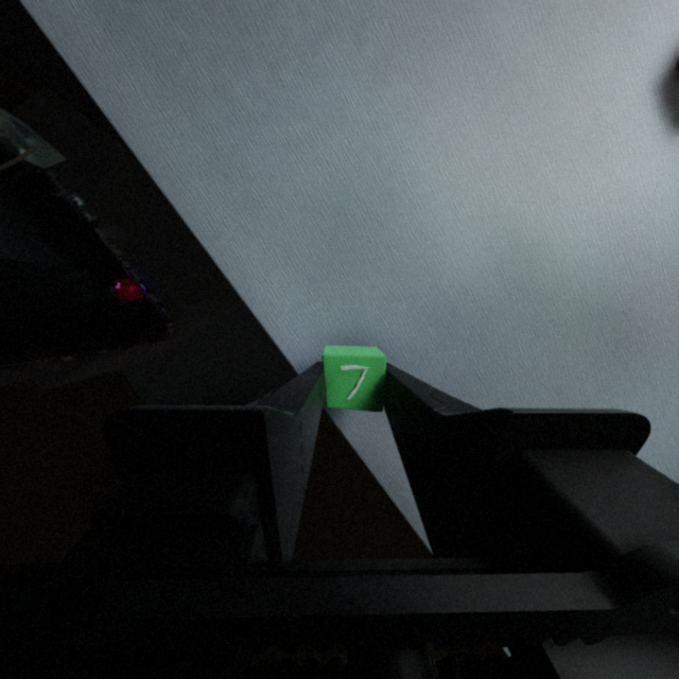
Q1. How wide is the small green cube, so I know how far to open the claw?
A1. approximately 2.9 centimeters

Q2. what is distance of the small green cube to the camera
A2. approximately 9.6 centimeters

